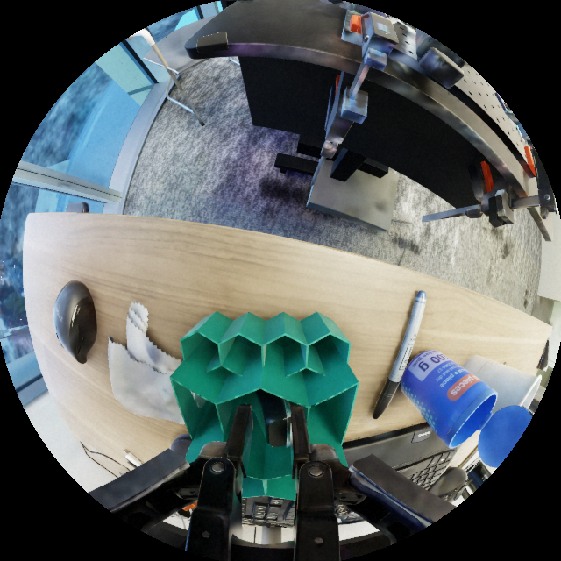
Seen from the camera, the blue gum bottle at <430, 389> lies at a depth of 10.9 cm.
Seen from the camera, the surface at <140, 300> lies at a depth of 14.5 cm.
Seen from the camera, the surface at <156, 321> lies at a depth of 14.7 cm.
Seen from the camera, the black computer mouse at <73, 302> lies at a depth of 11.9 cm.
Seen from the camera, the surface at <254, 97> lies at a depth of 22.8 cm.
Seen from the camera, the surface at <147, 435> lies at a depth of 17.0 cm.
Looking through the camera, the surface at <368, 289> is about 14.5 cm away.
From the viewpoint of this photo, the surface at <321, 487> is 3.9 cm away.
